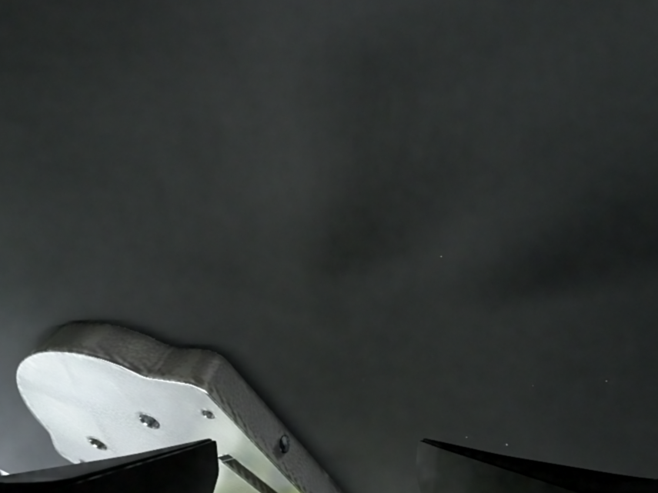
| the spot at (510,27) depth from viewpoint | 88 millimetres |
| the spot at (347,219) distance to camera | 130 millimetres |
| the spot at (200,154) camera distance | 129 millimetres |
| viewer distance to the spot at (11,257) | 189 millimetres |
